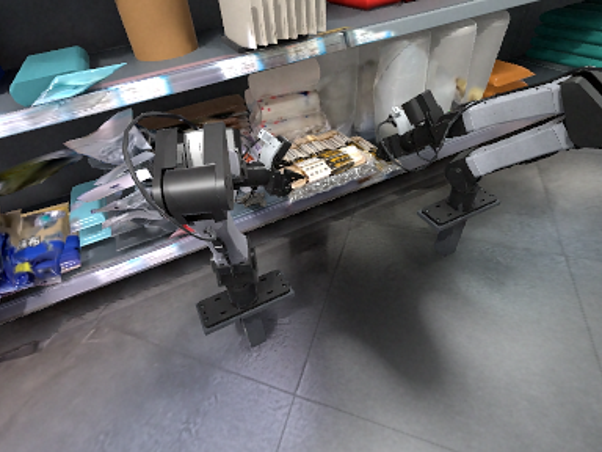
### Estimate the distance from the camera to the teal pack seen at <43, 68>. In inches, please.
25.2 inches.

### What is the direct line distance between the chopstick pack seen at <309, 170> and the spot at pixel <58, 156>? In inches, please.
26.6 inches.

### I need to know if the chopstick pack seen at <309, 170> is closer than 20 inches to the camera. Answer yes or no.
No.

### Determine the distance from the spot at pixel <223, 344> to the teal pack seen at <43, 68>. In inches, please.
29.0 inches.

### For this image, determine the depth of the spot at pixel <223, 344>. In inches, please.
33.1 inches.

